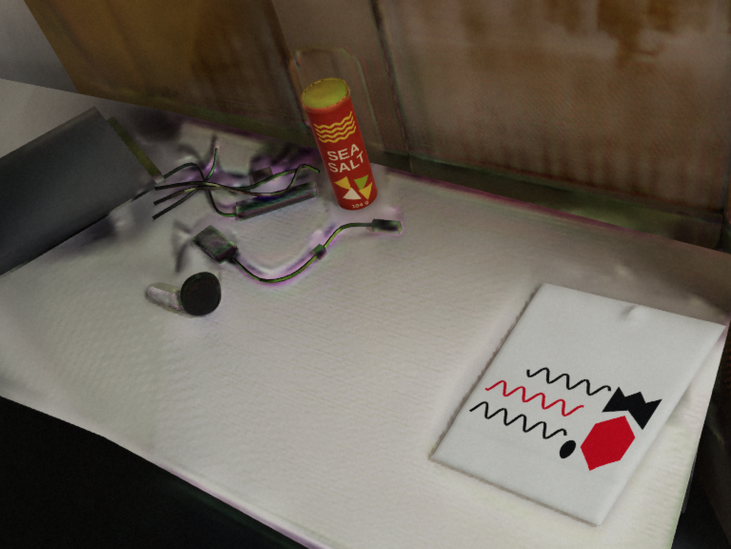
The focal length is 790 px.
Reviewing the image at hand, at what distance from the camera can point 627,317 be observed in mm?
1006

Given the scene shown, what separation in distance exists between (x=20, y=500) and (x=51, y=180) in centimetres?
47.5

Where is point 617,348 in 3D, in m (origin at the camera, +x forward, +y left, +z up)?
(0.985, -0.312, -0.092)

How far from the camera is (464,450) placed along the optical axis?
0.939 m

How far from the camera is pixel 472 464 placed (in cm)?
92.6

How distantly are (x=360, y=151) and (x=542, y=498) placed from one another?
1.889 feet

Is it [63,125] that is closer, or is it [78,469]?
[78,469]

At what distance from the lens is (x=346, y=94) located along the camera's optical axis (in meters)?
1.127

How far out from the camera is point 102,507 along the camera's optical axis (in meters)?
1.014

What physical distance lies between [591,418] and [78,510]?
65.3cm

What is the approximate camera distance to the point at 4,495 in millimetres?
1058

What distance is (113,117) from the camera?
1.560 m

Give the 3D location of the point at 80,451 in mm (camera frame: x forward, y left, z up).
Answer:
(1080, 388, -240)

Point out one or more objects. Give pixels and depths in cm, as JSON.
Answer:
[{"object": "power adapter", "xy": [217, 250], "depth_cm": 125.2}, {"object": "red cylindrical container", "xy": [353, 192], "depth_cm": 124.1}, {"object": "usb hub", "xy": [259, 206], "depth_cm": 130.4}]

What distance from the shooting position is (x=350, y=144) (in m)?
1.177

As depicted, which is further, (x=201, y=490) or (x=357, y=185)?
(x=357, y=185)

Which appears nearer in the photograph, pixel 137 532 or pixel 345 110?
pixel 137 532
